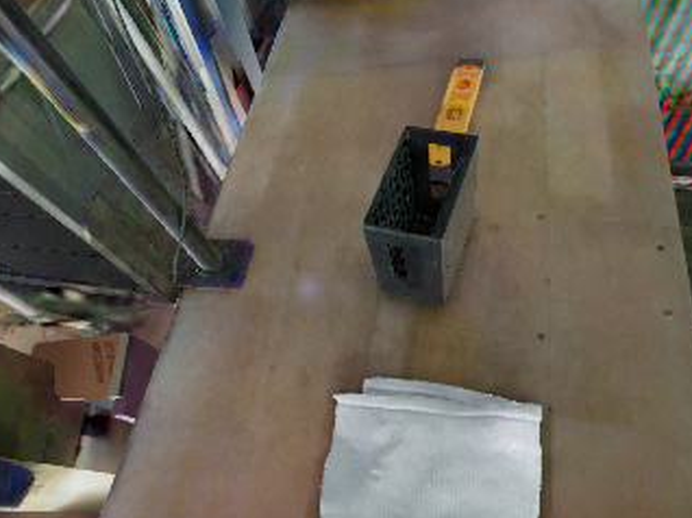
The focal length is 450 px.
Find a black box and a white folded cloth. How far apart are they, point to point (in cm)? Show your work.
Black box: at (394, 236), depth ≈ 42.4 cm
White folded cloth: at (451, 495), depth ≈ 42.3 cm
Difference in the image plane ≈ 24.7 cm
Depth difference = 42.4 − 42.3 = 0.1 cm
Distance = √(difference in the image plane² + depth difference²) = √(24.7² + 0.1²) = 24.7 cm
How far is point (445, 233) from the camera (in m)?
0.412
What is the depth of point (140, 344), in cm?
86.3
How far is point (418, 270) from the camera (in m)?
0.467
